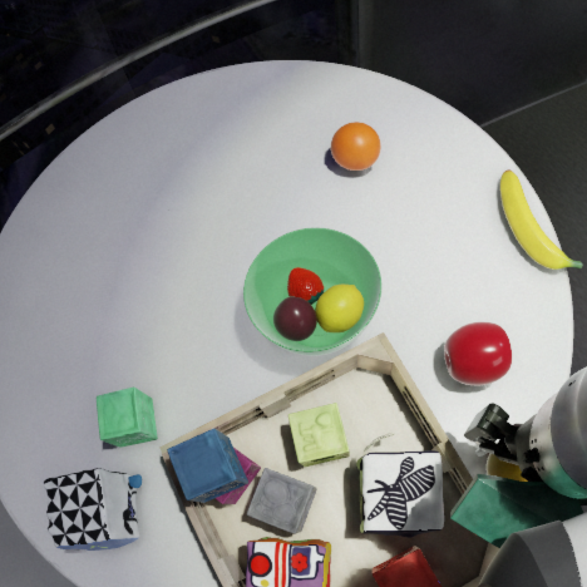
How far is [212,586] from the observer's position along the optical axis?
47.4 centimetres

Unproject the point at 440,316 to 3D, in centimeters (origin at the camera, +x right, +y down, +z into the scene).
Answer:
(18.2, 2.8, 58.1)

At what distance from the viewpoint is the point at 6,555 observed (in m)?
0.833

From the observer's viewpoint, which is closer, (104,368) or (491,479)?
(491,479)

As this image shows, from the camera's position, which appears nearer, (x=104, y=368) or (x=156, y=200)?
(x=104, y=368)

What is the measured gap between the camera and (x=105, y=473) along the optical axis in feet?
1.577

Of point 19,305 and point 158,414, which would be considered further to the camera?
point 19,305

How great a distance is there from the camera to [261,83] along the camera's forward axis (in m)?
0.814

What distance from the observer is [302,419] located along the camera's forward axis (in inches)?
19.40

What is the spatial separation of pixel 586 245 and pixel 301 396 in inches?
68.00

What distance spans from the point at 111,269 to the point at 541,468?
0.605 meters

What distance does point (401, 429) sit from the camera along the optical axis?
0.523 meters

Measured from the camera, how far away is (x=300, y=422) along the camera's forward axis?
49.2 centimetres

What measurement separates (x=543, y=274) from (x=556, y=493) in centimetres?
37.4

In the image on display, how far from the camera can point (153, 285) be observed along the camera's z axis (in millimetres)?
654

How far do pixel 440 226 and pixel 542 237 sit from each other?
5.52 inches

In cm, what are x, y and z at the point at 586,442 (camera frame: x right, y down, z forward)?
(16.1, 8.1, 22.4)
